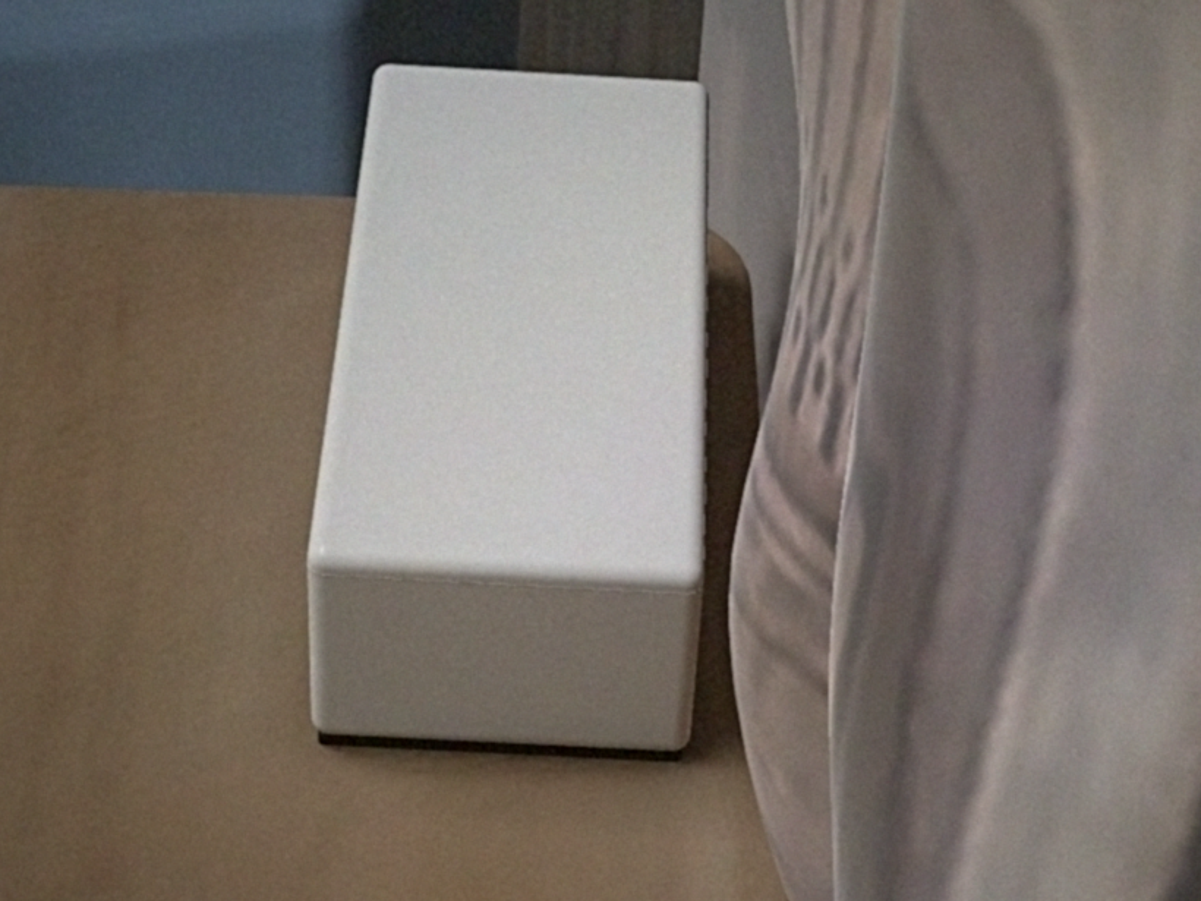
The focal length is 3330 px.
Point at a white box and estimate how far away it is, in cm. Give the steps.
Position in the image: (445, 513)
Edges: (329, 403), (705, 422)
Apparent span = √((705 - 329)² + (422 - 403)²) = 376 px
Physical span ≈ 6.4 cm
Distance from the camera = focal length × physical span / apparent span = 3330 × 6.4 / 376 = 56.7 cm
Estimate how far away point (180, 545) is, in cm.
60.1
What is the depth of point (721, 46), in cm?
76.7
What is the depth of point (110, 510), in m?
0.61
